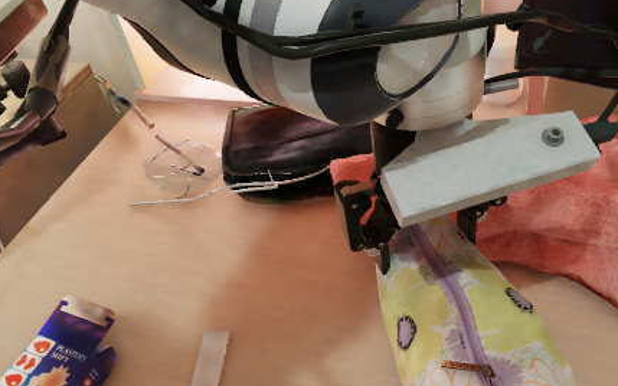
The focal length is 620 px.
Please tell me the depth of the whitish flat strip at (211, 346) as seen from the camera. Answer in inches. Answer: 25.1 inches
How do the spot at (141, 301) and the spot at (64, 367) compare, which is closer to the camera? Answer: The spot at (64, 367)
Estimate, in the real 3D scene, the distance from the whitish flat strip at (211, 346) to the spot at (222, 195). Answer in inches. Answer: 9.0 inches
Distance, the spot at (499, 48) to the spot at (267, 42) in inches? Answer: 21.2 inches
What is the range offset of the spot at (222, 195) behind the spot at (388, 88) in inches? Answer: 19.2 inches
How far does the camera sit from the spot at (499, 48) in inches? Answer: 29.8 inches
